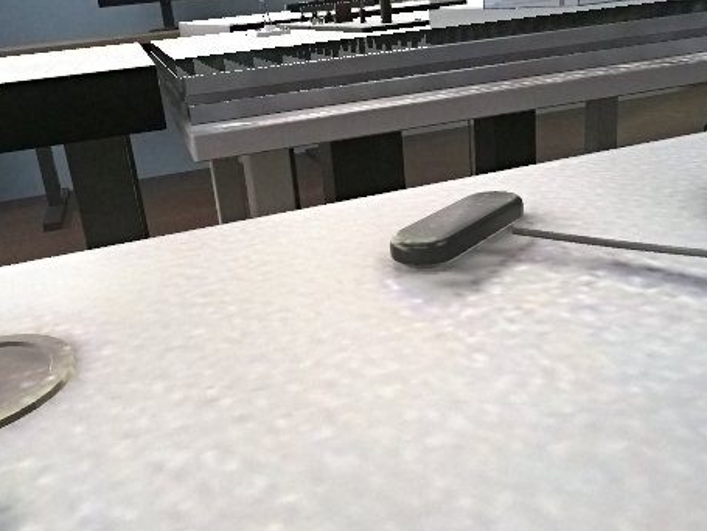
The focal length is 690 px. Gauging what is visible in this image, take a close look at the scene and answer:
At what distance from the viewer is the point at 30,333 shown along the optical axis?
0.225 metres

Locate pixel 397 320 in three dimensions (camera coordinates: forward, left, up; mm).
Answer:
(208, -13, -16)

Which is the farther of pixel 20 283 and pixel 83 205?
pixel 83 205

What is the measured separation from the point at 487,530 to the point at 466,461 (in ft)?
0.063

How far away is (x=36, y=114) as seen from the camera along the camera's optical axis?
52.2cm

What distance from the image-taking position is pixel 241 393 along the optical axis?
0.178 meters

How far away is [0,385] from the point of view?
0.192 m

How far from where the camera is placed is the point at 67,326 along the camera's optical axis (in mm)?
227

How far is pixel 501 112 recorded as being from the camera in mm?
601

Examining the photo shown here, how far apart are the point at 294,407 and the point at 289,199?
1.649 ft

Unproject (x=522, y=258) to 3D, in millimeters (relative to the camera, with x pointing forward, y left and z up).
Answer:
(244, -59, 3)

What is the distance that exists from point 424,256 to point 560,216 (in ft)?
0.250

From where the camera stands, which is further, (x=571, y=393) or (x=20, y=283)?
(x=20, y=283)

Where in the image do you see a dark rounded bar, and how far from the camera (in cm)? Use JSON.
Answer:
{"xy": [434, 244], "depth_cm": 23.7}

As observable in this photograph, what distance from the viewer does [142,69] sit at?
0.538m

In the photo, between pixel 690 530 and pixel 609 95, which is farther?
pixel 609 95

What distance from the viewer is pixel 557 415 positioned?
157mm

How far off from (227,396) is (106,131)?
42.6cm
